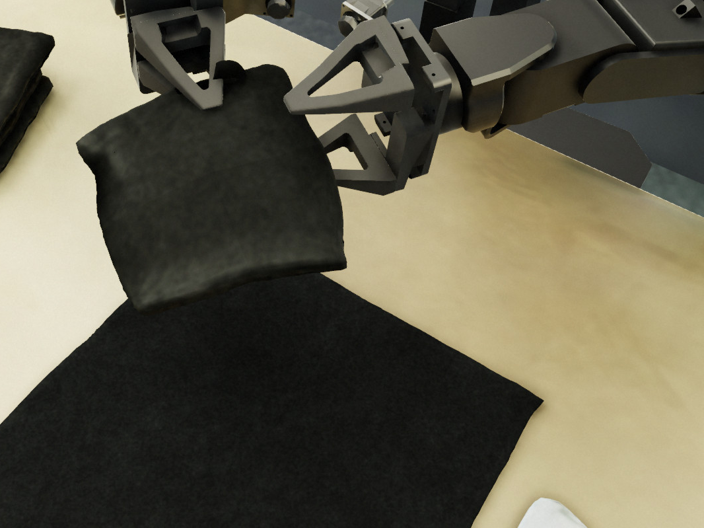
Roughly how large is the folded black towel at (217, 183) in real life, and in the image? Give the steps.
Actual size ≈ 15.8 cm
Edges: (99, 218), (326, 152)
Apparent size = √((326 − 99)² + (218 − 152)²) = 236 px
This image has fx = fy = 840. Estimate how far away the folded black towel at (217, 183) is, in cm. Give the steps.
Distance from the camera = focal length × actual size ÷ apparent size = 840 × 15.8 ÷ 236 = 56.2 cm
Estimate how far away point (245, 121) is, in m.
0.580
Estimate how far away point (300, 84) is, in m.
0.551
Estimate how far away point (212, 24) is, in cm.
60.4
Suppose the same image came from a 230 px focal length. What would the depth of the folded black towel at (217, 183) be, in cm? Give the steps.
Distance from the camera = focal length × actual size ÷ apparent size = 230 × 15.8 ÷ 236 = 15.4 cm
